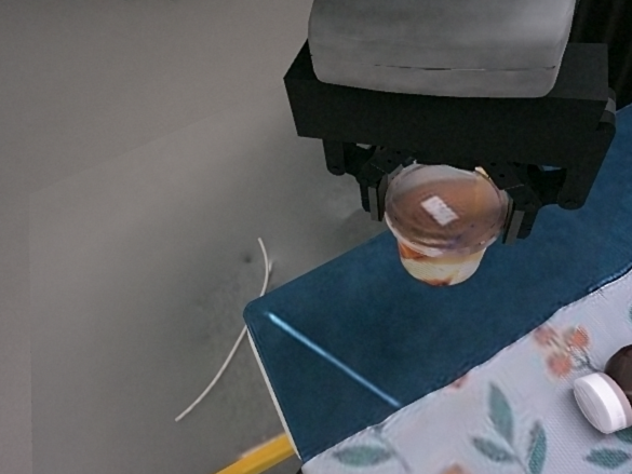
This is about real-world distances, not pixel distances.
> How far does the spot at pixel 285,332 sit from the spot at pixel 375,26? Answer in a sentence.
From the spot at pixel 375,26 to the spot at pixel 285,332 it is 0.353m.
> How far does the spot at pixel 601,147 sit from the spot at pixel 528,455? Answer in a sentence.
From the spot at pixel 528,455 to the spot at pixel 601,147 it is 0.243m.
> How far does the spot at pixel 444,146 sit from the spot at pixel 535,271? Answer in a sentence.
From the spot at pixel 535,271 to the spot at pixel 444,146 it is 0.331m.
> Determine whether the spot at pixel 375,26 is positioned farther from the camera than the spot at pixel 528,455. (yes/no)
no
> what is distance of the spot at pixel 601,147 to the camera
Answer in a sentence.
In camera coordinates, the spot at pixel 601,147 has a depth of 0.198m.
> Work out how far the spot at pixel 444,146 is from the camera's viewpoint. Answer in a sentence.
The camera's distance to the spot at pixel 444,146 comes out to 0.141m.
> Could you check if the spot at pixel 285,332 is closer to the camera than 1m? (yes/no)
yes
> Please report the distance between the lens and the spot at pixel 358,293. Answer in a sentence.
From the lens, the spot at pixel 358,293 is about 0.440m away.
